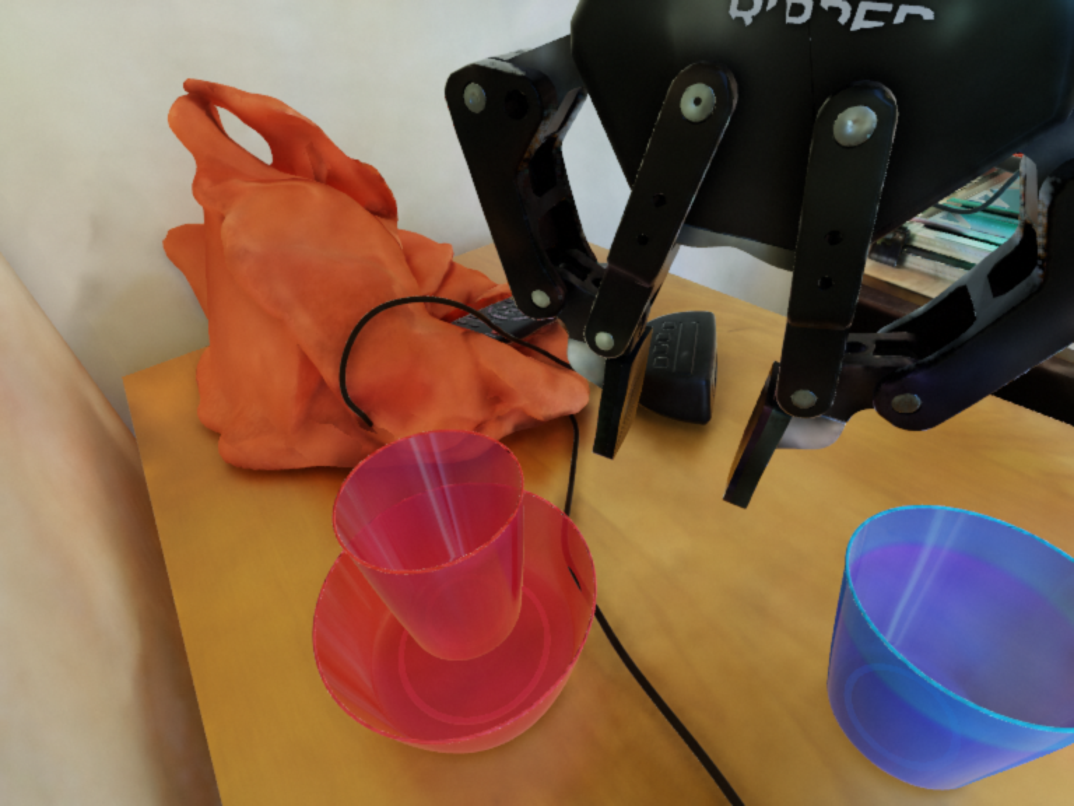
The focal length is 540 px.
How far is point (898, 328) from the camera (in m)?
0.126
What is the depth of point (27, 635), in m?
0.201
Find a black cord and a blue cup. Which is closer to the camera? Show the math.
Black cord: at (642, 682), depth ≈ 20.9 cm
Blue cup: at (968, 705), depth ≈ 14.8 cm
Depths: 14.8 < 20.9
Closer: blue cup
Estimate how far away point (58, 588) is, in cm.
24.3
